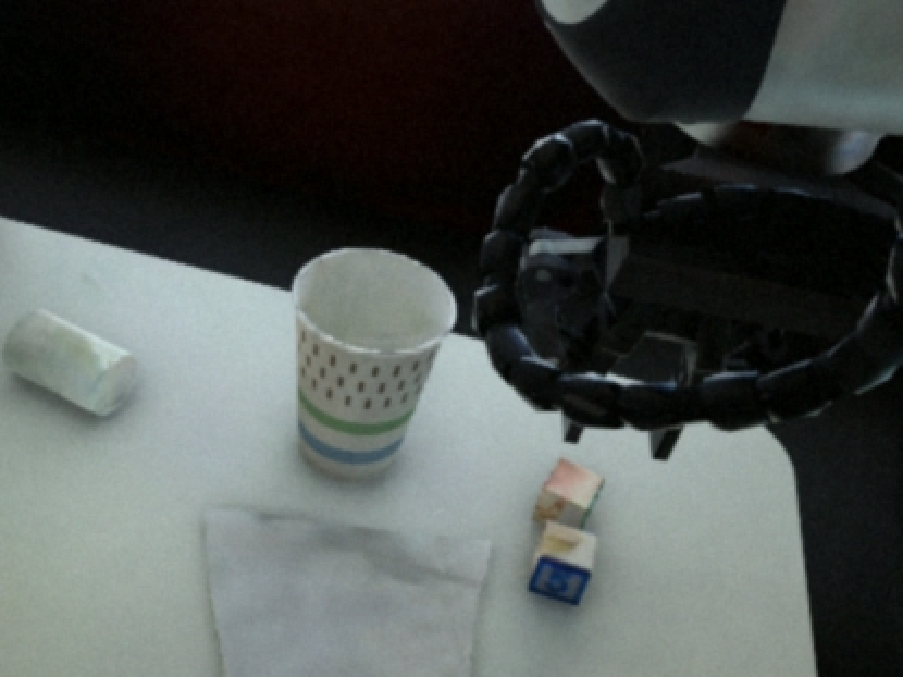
longest side of the white cylinder near (55, 351) (inches) = 3.0
approx. length of the white patterned paper cup near (377, 345) (inches) = 5.1
gripper opening for the white patterned paper cup near (377, 345) (inches) = 3.0
the letter cube near (558, 571) breadth (inches) = 1.2
the white cylinder near (55, 351)_width (inches) = 1.5
the white cylinder near (55, 351) depth from viewpoint (inches) = 24.4
the white patterned paper cup near (377, 345) distance from the letter cube near (558, 571) (inches) = 6.6
